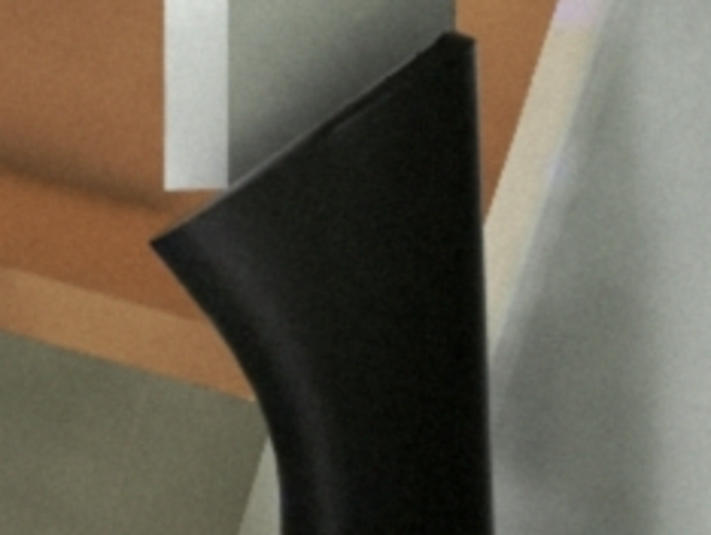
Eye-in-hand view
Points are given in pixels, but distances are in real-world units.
what is distance between the spot at x=53, y=19 and the spot at x=384, y=196 Answer: Approx. 23.9 centimetres
depth of the spot at x=10, y=369 Answer: Approx. 106.2 centimetres
From where this photo was taken, how far away is the spot at x=384, y=196? Answer: Approx. 11.4 centimetres
Who is nearer to the camera, the spot at x=147, y=487 or the spot at x=53, y=19? Answer: The spot at x=53, y=19
Could you estimate how far the spot at x=47, y=417 is from the camera? Answer: Approx. 107.0 centimetres
Compute the depth of the spot at x=135, y=314 in camera coordinates. Answer: Approx. 25.3 centimetres
From the camera, how far is the spot at x=372, y=311? Answer: Approx. 11.5 centimetres
Now find how far the spot at x=147, y=487 is from the spot at x=10, y=369. Answer: Approx. 13.7 centimetres
